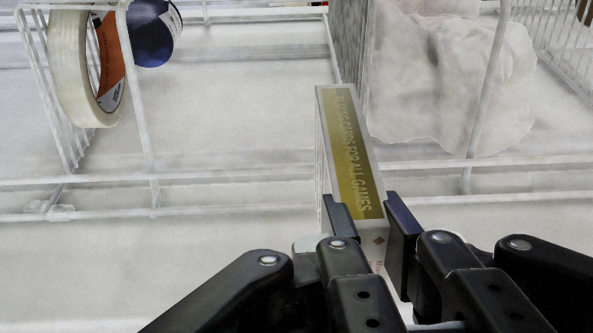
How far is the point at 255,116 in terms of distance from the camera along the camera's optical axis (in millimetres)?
395

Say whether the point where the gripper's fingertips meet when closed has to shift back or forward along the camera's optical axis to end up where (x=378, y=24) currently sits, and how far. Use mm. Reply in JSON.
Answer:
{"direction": "forward", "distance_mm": 121}

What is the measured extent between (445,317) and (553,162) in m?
0.22

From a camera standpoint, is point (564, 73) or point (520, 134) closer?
point (520, 134)

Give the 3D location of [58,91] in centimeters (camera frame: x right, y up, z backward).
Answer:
(-14.7, 4.6, -30.1)

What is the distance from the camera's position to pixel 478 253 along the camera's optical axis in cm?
13.1

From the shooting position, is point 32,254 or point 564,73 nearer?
point 32,254

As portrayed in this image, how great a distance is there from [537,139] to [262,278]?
1.037 ft

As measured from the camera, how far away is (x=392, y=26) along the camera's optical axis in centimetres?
29.5

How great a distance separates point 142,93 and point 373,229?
331 millimetres

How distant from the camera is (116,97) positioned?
0.37 m

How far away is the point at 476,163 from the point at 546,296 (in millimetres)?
173

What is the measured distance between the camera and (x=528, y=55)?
0.38 metres

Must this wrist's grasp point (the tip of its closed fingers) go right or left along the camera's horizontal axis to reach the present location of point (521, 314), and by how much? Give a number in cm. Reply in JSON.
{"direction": "right", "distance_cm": 1.9}

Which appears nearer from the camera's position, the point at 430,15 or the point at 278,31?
the point at 430,15

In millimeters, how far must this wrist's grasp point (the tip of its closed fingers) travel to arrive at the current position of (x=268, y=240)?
117

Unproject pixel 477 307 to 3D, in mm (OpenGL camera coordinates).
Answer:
(34, -27, -92)

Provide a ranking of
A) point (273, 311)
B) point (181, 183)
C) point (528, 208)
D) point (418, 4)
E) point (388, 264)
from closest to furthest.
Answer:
point (273, 311)
point (388, 264)
point (528, 208)
point (181, 183)
point (418, 4)

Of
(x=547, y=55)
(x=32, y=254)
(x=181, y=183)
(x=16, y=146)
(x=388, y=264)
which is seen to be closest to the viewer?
(x=388, y=264)

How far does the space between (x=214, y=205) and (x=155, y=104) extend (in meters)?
0.15

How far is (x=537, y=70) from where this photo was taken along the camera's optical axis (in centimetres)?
44.9

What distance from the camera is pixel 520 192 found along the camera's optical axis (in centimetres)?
30.9

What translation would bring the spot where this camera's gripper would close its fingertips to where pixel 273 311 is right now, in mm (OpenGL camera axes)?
(-27, -17, 53)

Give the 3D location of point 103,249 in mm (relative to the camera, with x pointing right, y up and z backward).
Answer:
(-110, -47, -278)

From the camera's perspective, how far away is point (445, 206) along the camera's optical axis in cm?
30.0

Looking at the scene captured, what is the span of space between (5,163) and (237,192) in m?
0.18

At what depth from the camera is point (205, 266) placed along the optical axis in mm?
266
